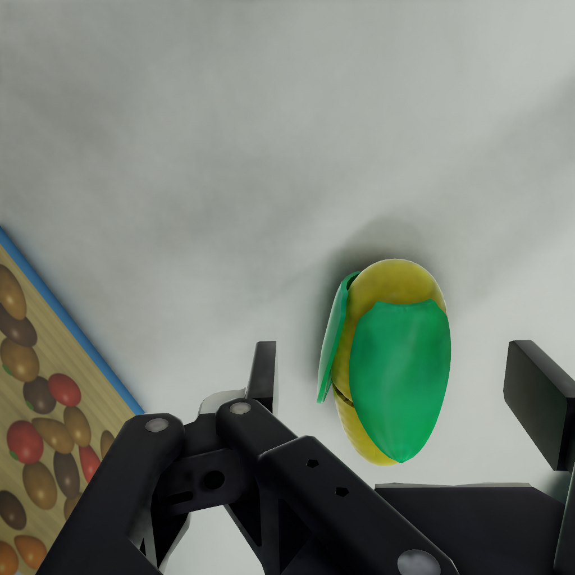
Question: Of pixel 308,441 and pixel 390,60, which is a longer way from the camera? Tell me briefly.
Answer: Of the two, pixel 308,441 and pixel 390,60, the farther is pixel 390,60.

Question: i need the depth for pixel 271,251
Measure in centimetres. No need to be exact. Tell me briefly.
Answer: In camera coordinates, pixel 271,251 has a depth of 19 centimeters.

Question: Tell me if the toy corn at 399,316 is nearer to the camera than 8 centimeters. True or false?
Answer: false

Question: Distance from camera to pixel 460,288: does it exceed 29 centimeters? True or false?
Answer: false

